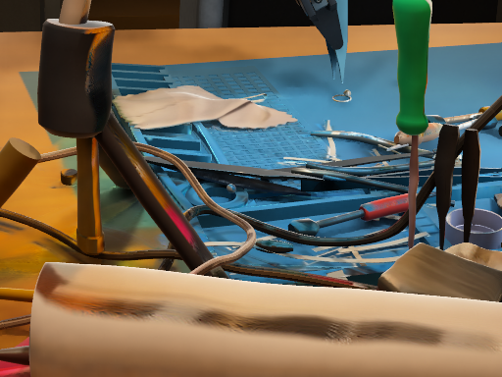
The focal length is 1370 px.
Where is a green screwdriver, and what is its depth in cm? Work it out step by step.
Pixel: (420, 13)
Opposite edges: (396, 124), (428, 124)
Apparent span = 428 - 396 = 32 px
Real span: about 1.5 cm
Distance from the camera = focal length * real span / apparent span = 1370 * 1.5 / 32 = 64.2 cm
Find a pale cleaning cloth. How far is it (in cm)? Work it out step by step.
Pixel: (249, 116)
Opposite edges: (115, 107), (265, 106)
Apparent span = sqrt((265 - 115)^2 + (107 - 106)^2) = 150 px
Real span: about 9.8 cm
Distance from the camera = focal length * real span / apparent span = 1370 * 9.8 / 150 = 89.5 cm
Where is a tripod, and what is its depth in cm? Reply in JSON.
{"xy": [75, 55], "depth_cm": 62.5}
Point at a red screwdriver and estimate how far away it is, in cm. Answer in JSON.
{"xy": [385, 203], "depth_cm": 73.0}
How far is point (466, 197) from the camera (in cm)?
66.7
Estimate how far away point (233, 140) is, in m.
0.840
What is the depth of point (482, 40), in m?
1.054
